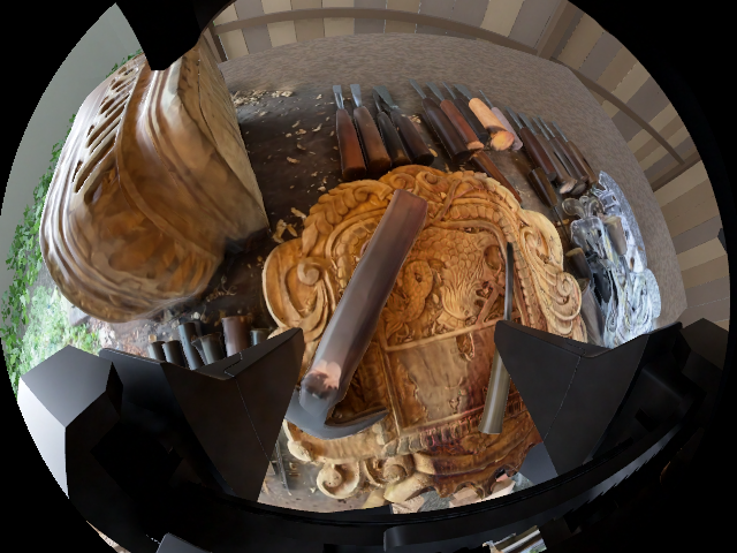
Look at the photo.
Would the crumpled silvery sheets near (615, 330) be farther from the viewpoint than the olive-brown handled chisel near (493, 418)? (yes/no)

yes

From where this photo was taken, how far away is the brown handled hammer near (355, 308), in inches?

It's about 8.7 in away.

Depth reading at pixel (392, 283), in inches?

It's roughly 9.2 in from the lens.

need distance the crumpled silvery sheets near (615, 330) to the brown handled hammer near (355, 308)
Measure in inches.

Best guess: 17.1 in.

